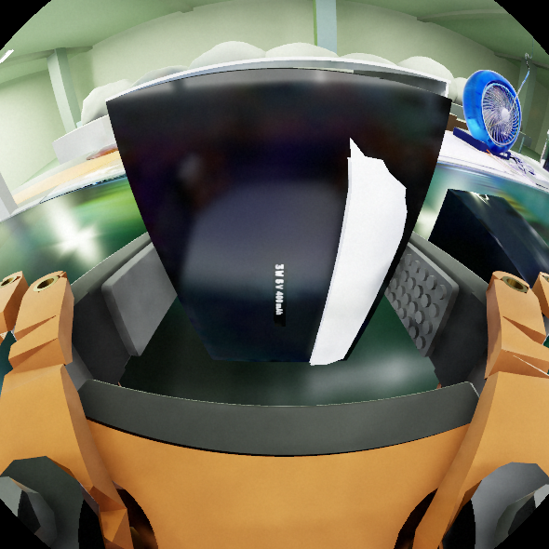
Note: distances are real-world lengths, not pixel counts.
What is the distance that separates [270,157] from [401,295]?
0.049 metres

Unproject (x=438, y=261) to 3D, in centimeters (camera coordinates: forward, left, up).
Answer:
(4.8, -3.9, 0.3)

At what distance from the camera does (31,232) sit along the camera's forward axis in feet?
0.926

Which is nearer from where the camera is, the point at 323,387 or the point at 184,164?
the point at 184,164

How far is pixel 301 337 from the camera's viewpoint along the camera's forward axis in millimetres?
92

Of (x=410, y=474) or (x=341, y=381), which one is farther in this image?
(x=341, y=381)

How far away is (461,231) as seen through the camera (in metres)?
0.127

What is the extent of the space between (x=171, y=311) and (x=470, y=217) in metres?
0.213

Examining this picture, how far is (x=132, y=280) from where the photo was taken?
4.9 cm

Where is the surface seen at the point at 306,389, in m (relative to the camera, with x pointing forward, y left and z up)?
(0.122, -0.018, -0.063)

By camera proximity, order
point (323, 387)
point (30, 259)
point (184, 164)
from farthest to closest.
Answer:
point (30, 259)
point (323, 387)
point (184, 164)

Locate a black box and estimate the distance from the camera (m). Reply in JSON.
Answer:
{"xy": [252, 292], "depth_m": 0.072}

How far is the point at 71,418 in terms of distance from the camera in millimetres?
12

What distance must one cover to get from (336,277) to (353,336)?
41 mm

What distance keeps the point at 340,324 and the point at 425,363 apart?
3.64 inches

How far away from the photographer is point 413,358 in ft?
0.418

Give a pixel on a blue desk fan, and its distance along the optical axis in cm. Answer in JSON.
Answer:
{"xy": [488, 110], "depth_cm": 37.9}

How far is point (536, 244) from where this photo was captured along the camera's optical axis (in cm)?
9.3

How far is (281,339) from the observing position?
94 mm
